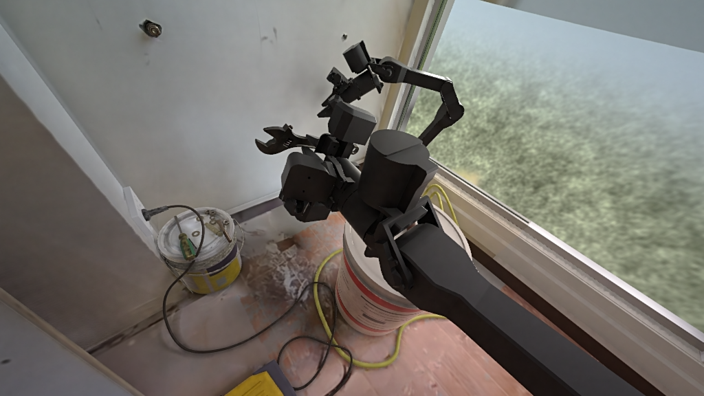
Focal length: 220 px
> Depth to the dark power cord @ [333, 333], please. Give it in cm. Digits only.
65.9
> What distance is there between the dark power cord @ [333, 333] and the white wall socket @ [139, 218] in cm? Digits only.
58.1
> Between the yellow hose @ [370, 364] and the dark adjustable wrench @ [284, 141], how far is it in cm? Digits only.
66.6
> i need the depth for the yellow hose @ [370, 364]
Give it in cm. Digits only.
63.0
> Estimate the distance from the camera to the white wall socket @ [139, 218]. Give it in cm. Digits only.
47.7
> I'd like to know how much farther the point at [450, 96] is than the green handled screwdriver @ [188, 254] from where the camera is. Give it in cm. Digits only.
12.2
